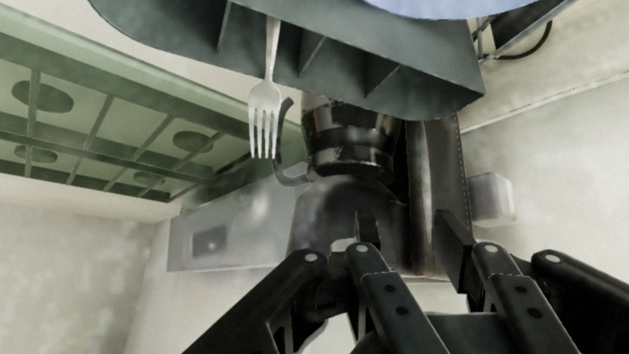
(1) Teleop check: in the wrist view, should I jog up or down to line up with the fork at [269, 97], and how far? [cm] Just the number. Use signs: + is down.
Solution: -5.4
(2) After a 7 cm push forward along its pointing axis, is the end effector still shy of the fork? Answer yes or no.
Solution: Yes
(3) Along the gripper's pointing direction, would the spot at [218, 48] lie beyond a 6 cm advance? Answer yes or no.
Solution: Yes
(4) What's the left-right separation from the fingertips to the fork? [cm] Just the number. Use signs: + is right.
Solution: -9.2
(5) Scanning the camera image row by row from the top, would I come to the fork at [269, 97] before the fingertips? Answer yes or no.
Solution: Yes
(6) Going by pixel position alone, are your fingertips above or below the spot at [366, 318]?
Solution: Above
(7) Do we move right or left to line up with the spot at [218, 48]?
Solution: left
